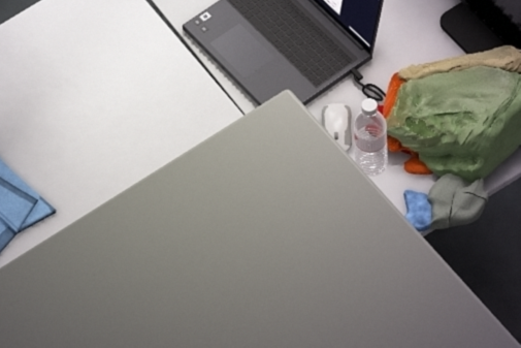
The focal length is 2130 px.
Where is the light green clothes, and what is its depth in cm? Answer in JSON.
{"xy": [476, 124], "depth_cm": 418.0}
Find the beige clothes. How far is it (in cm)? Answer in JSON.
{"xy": [503, 56], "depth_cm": 425.7}
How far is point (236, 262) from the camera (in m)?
2.94
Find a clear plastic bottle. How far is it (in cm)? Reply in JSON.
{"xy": [364, 155], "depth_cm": 422.9}
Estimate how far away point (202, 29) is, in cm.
451.5
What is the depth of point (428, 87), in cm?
425.8
